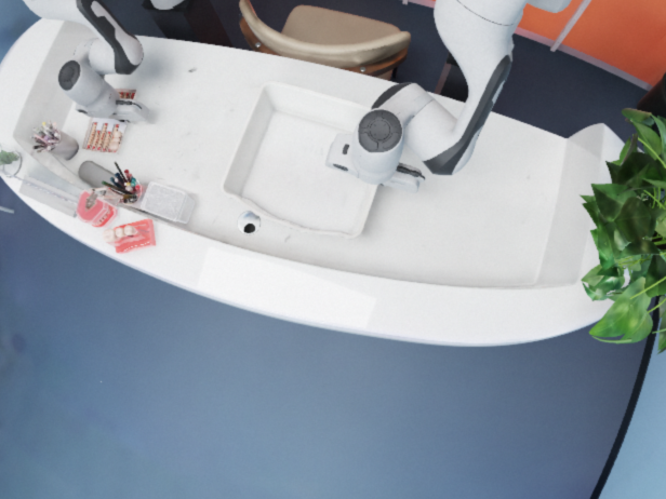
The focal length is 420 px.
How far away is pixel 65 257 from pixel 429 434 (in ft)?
6.31

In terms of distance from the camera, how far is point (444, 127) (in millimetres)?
651

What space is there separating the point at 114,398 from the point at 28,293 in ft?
2.46

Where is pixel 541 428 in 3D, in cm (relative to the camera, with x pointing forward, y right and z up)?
(162.6, 94.9, -80.5)

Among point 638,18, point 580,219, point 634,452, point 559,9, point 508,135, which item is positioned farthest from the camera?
point 634,452

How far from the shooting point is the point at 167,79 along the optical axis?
1060 mm

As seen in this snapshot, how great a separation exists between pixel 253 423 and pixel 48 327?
1173mm

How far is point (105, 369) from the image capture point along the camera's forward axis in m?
1.75

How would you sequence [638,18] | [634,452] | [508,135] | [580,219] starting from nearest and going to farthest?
[580,219]
[508,135]
[638,18]
[634,452]

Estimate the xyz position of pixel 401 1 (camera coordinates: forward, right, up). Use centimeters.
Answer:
(185.2, 37.8, 124.1)

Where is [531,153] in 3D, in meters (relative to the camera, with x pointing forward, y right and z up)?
(0.997, 0.523, 0.240)

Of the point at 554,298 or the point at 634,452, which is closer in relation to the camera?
the point at 554,298

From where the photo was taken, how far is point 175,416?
1.72 metres

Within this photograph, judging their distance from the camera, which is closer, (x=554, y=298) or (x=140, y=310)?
(x=554, y=298)

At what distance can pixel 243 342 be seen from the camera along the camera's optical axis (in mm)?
1734

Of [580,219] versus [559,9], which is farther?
[580,219]

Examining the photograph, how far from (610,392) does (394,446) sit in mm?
1058

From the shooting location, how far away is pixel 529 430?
5.345ft

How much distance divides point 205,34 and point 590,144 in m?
1.23

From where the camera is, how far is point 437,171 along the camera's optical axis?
68.3 cm

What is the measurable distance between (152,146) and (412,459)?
1.58 meters

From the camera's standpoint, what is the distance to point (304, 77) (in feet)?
3.42

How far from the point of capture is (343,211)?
3.278ft
